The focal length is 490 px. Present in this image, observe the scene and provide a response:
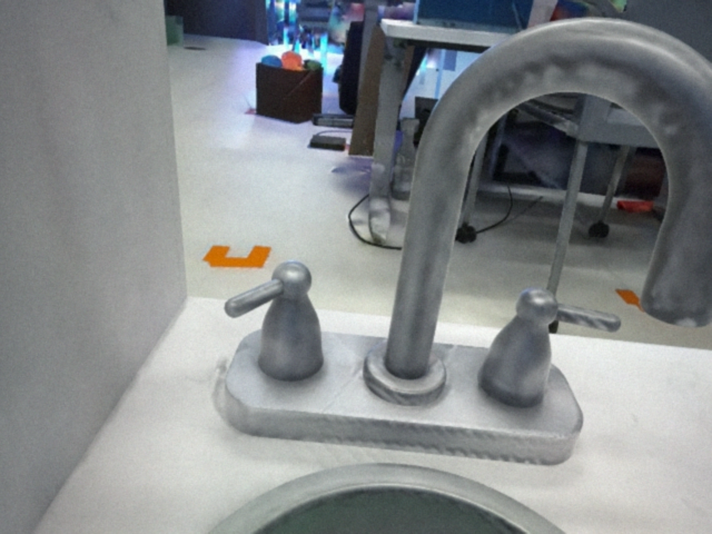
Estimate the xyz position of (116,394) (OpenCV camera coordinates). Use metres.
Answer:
(-0.104, 0.055, 0.212)

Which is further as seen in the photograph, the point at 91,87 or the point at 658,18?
the point at 658,18

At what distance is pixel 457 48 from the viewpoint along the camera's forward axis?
1386 mm

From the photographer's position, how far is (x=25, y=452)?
6.04 inches

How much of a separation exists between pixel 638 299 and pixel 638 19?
0.688 m

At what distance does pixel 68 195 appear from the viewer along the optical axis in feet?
0.531

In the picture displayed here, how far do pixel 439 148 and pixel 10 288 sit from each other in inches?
5.37

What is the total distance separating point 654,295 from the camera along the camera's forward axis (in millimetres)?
143

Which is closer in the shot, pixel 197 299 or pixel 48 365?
pixel 48 365

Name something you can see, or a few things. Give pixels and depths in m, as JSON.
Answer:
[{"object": "tap spout", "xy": [656, 69], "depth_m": 0.122}, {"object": "faucet handle", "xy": [290, 338], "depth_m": 0.204}]

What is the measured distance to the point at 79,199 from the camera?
168 mm

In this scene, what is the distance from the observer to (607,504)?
191mm

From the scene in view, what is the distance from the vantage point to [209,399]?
22.0 centimetres

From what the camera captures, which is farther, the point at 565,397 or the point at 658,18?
the point at 658,18

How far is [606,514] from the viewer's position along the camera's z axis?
0.613 feet

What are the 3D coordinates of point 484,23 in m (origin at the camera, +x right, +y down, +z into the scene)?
(0.314, -0.594, 1.193)

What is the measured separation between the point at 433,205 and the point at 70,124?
12.3cm

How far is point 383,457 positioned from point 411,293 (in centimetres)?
7.0
